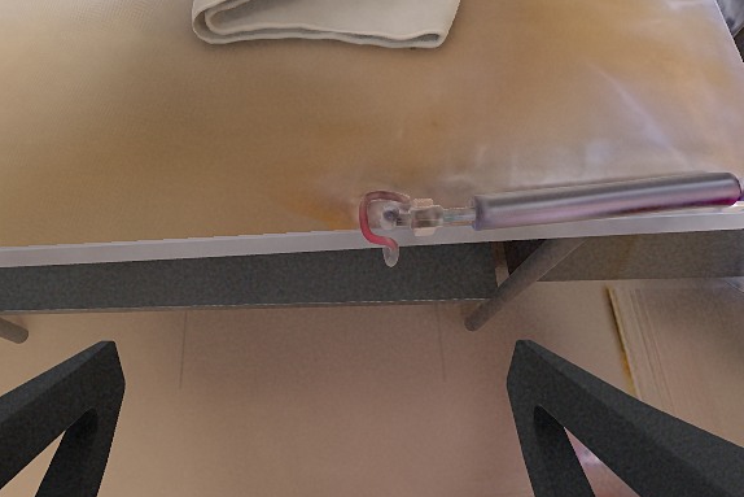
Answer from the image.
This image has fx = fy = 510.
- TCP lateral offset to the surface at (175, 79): 13.5 cm to the left
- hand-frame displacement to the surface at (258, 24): 5.6 cm to the left, then 2.4 cm up, then 43.9 cm forward
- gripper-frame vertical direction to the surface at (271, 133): down
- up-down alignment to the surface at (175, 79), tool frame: 2.2 cm down
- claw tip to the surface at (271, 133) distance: 37.4 cm
